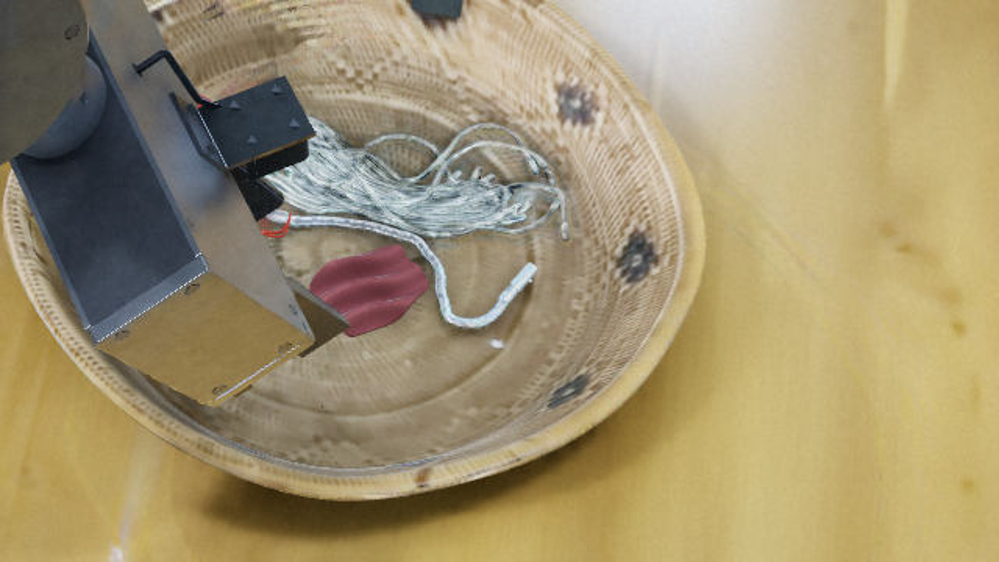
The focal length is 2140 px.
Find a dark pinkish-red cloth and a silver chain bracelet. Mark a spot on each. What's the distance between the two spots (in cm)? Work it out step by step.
Dark pinkish-red cloth: at (376, 298), depth ≈ 96.0 cm
Silver chain bracelet: at (362, 227), depth ≈ 97.7 cm
Offset across the image ≈ 3.4 cm
Depth offset = 97.7 - 96.0 = 1.7 cm
Distance = √(offset across the image² + depth offset²) = √(3.4² + 1.7²) = 3.8 cm
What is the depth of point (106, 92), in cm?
68.2
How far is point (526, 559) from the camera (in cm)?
91.2
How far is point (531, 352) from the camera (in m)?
0.95
